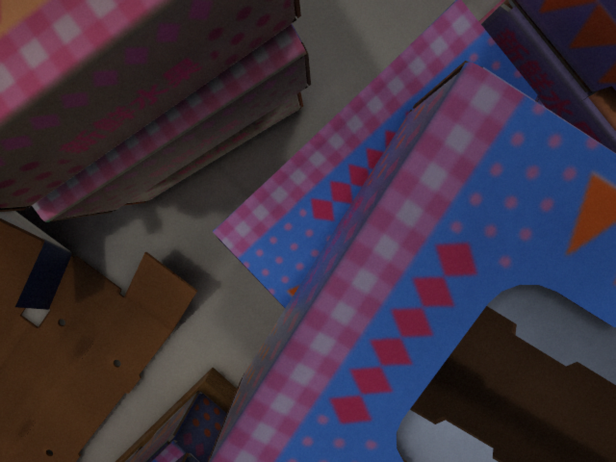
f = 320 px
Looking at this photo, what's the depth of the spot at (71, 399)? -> Approximately 48.4 centimeters
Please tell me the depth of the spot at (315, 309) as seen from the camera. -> Approximately 15.8 centimeters
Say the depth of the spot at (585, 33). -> Approximately 19.8 centimeters
